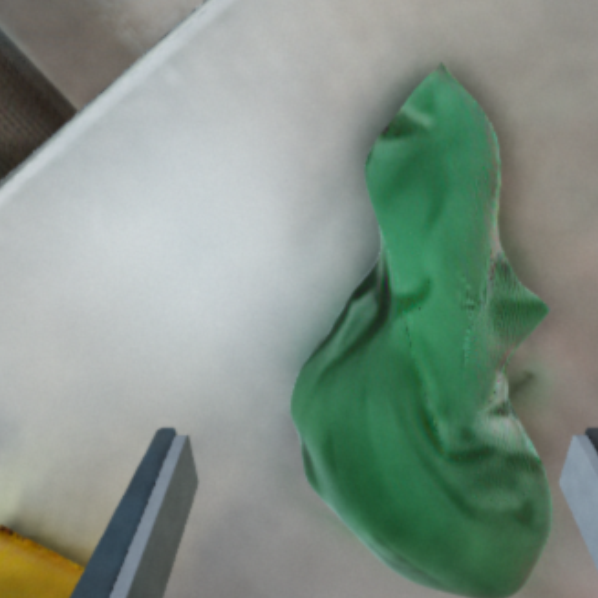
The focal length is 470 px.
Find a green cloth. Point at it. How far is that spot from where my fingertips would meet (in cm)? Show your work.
Where the fingertips would meet: at (379, 458), depth: about 11.4 cm
Green cloth: at (421, 386), depth: about 12.8 cm
Ahead = object depth - fingertip depth = 12.8 - 11.4 = 1.4 cm
Right of the fingertips: about 1.2 cm
Down from the fingertips: about -1.3 cm
Straight-line distance = sqrt(ahead^2 + right^2 + down^2) = sqrt(1.4^2 + 1.2^2 + (-1.3)^2) = 2.3 cm
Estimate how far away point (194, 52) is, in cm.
13.7
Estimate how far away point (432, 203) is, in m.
0.124
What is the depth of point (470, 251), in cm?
12.0
